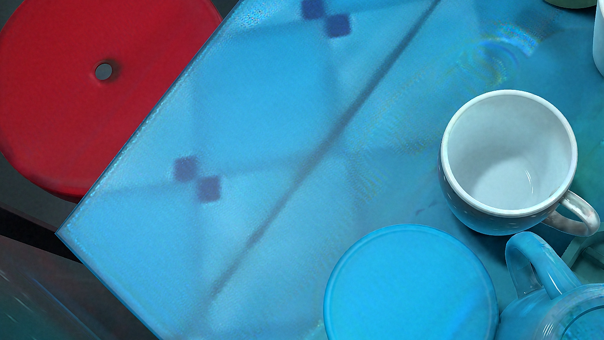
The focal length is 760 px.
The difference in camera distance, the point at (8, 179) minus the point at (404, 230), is 91 cm.
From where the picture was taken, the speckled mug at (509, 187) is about 54 cm away.
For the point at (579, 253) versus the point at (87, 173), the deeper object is the point at (87, 173).
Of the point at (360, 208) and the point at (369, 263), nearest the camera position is the point at (369, 263).
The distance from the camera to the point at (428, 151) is 57 cm.
